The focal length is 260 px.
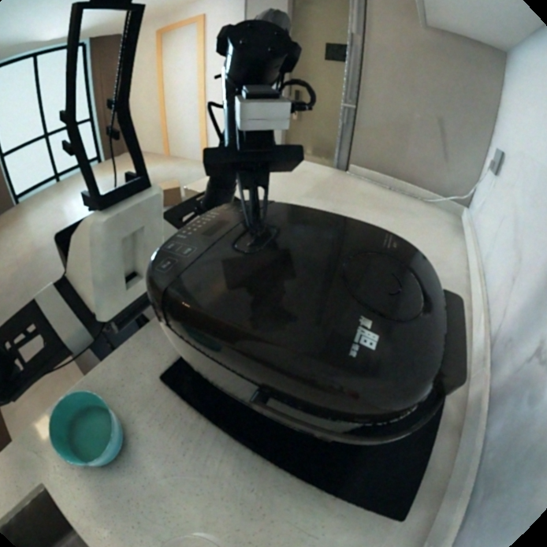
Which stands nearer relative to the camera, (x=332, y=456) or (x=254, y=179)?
(x=254, y=179)

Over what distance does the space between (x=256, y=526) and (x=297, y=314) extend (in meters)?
0.281

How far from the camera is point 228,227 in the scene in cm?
30.6

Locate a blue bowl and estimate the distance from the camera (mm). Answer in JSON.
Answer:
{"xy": [87, 438], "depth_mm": 238}

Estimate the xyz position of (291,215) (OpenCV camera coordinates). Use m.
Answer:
(0.024, -0.076, 0.332)

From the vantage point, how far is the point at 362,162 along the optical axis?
40.82 inches

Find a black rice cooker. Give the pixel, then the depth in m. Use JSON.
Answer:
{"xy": [321, 355], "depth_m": 0.175}

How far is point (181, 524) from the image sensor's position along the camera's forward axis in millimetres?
195

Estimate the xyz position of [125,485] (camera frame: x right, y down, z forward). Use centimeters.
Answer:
(-19.2, 28.6, 22.0)

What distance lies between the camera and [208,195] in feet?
2.057

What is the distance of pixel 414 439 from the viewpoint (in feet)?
0.948

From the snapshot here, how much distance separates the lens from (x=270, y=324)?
7.70 inches

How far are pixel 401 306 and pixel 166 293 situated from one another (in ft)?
0.718

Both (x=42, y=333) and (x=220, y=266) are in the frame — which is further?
(x=42, y=333)

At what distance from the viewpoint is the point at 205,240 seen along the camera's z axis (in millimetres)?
284

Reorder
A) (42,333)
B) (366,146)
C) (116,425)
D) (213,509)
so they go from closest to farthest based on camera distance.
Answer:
(213,509), (116,425), (42,333), (366,146)

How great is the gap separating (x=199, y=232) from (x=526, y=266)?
57.4 centimetres

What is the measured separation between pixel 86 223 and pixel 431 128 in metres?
1.135

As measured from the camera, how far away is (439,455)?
265 mm
